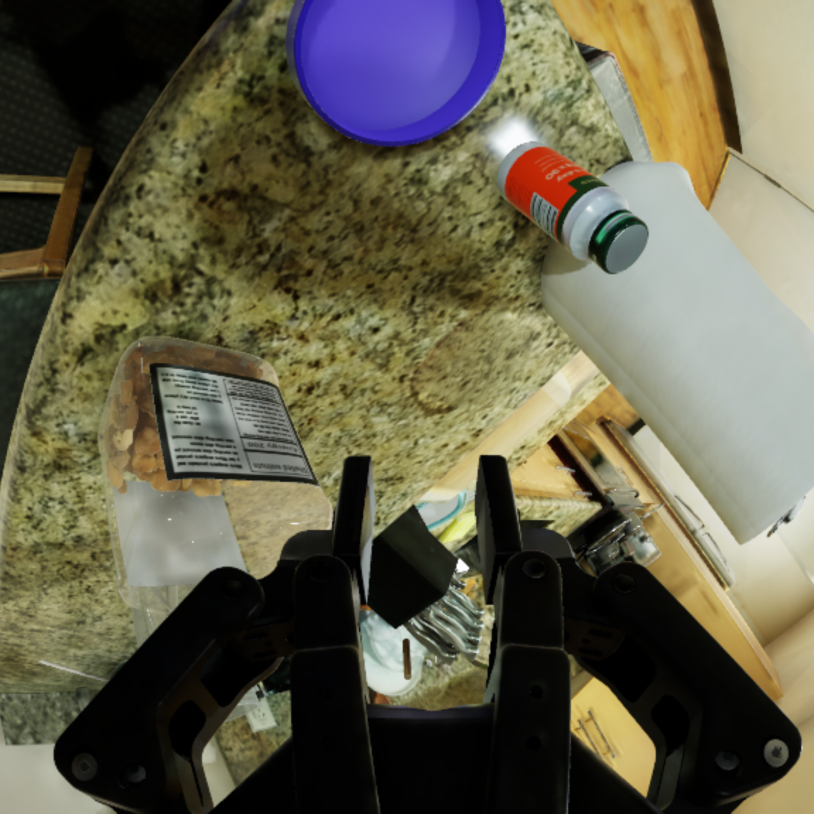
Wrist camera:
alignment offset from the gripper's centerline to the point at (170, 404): left by 13.5cm, then down by 3.2cm
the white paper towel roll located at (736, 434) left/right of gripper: right
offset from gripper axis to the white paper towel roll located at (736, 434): right by 21.4cm, then down by 7.1cm
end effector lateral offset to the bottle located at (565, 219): right by 8.5cm
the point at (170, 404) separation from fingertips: 16.8cm
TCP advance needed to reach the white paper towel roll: 11.9cm
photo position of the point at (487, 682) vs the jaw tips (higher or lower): lower
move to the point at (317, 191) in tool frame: left by 6.1cm, then up by 6.2cm, then forward by 17.7cm
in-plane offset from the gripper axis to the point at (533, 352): right by 12.0cm, then down by 12.5cm
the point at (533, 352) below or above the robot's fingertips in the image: above
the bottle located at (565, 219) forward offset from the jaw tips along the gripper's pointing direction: 17.4cm
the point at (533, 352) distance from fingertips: 39.3cm
